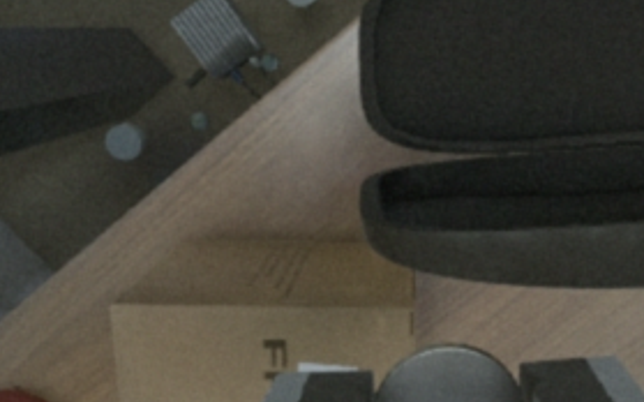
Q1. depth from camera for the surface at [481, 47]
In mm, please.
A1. 165 mm.

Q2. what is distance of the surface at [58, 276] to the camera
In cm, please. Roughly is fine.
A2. 40 cm.

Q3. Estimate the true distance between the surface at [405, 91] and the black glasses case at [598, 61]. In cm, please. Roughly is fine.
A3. 7 cm.

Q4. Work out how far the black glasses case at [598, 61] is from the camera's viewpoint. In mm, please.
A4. 161 mm.

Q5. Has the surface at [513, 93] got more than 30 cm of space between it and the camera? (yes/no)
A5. No.

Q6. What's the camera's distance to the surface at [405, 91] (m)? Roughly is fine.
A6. 0.17 m.

